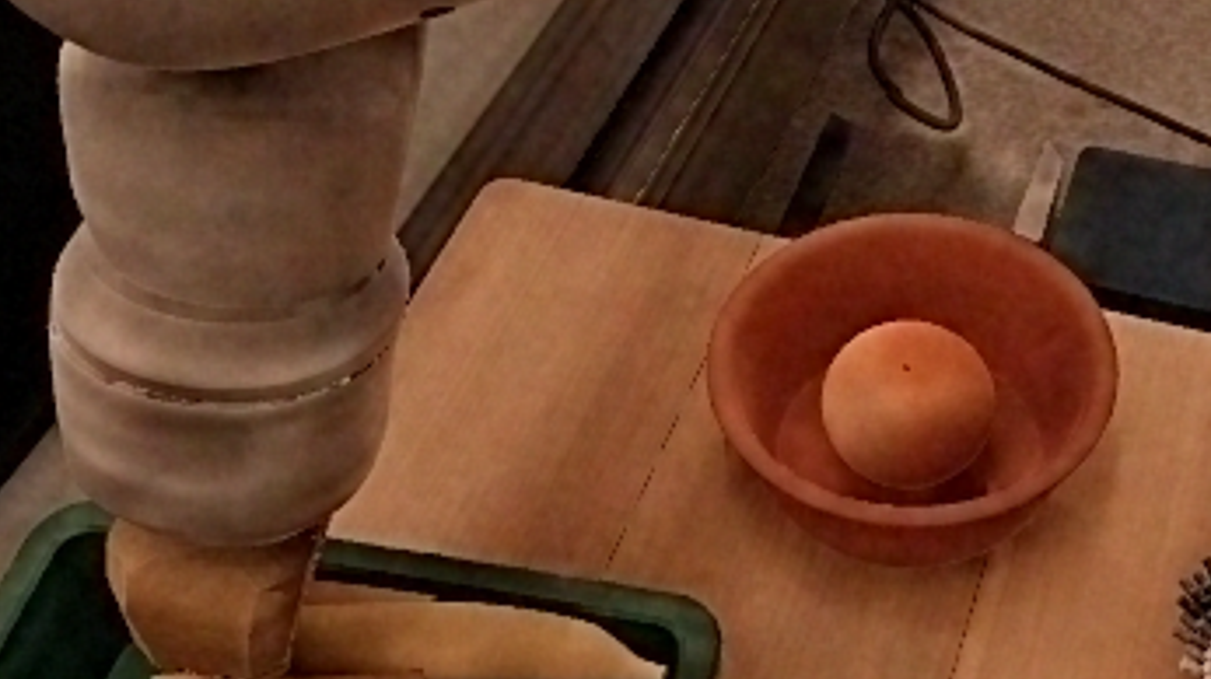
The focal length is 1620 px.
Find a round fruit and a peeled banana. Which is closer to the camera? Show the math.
Round fruit: pixel (939, 390), depth ≈ 64.8 cm
Peeled banana: pixel (383, 638), depth ≈ 51.4 cm
Comparison: 51.4 < 64.8
Closer: peeled banana
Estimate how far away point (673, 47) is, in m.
1.491
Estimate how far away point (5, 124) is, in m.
0.736
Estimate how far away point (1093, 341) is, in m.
0.656
